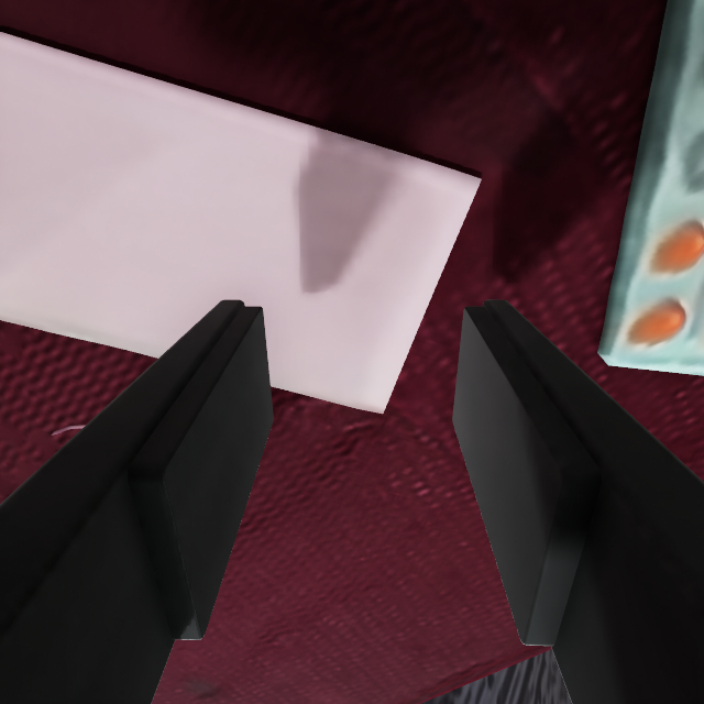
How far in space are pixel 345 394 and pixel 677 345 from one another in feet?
0.257

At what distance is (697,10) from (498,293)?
0.058 m

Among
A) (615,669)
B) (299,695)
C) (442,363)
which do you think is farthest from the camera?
(299,695)

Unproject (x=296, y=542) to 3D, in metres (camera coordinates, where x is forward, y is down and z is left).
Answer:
(0.140, 0.059, 0.017)

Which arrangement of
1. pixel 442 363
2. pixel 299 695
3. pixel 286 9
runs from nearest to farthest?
pixel 286 9 → pixel 442 363 → pixel 299 695

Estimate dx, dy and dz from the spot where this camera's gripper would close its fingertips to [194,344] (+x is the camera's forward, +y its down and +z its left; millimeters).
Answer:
(-21, -3, 22)

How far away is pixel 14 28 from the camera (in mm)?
81

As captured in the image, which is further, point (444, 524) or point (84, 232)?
point (444, 524)

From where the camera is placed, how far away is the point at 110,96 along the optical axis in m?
0.084

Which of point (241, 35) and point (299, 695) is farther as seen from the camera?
point (299, 695)

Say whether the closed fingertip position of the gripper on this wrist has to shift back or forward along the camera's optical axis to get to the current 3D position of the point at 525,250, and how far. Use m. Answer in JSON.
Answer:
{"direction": "forward", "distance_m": 0.020}

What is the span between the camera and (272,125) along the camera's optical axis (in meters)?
0.086

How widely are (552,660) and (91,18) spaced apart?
1.782 feet

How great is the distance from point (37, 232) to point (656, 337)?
0.137 metres

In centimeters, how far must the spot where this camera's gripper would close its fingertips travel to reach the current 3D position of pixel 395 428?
4.7

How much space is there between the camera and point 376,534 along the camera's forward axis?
13.8 cm

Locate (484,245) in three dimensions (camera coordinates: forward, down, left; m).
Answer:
(0.098, -0.023, -0.029)

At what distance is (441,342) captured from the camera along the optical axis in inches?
4.27

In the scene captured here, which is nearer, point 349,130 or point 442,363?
point 349,130

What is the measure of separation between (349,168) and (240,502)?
0.213ft

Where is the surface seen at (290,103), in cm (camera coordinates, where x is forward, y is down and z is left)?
(8.6, -4.7, 1.2)

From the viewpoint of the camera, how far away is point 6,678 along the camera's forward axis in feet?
0.080

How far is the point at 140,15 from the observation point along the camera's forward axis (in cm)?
8.0

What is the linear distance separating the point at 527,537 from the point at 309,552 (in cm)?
11.2

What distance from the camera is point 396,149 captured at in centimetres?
8.9

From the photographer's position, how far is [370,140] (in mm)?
89

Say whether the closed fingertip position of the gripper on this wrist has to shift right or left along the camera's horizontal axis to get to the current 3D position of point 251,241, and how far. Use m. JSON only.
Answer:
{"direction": "left", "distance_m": 0.023}
